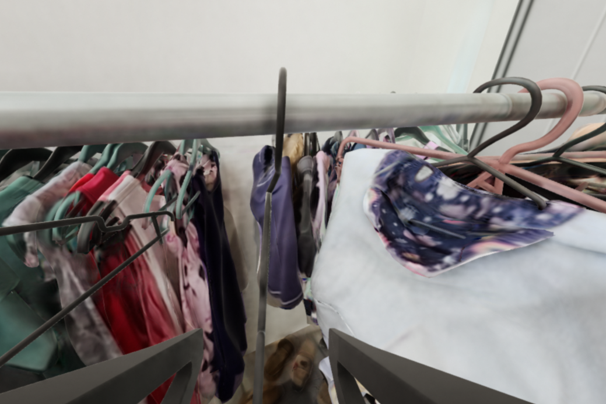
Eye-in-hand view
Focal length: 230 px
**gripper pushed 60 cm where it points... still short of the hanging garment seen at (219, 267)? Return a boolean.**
False

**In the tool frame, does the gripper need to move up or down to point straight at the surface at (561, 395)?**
Down

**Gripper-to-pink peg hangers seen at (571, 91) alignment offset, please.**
Right by 25.7 cm, then up by 15.7 cm

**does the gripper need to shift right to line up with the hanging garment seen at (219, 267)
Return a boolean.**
False

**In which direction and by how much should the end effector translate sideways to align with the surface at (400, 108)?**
Right by 8.7 cm

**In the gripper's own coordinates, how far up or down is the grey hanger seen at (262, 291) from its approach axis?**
Up by 1.7 cm

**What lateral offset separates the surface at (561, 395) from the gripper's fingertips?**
Right by 25.1 cm

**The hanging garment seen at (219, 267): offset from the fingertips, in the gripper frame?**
Left by 11.8 cm, then down by 9.0 cm, then forward by 38.4 cm

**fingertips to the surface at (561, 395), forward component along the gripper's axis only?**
Approximately 8.2 cm

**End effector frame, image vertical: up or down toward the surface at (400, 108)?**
Up

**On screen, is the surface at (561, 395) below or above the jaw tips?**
Below

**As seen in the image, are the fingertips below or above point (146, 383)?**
Above

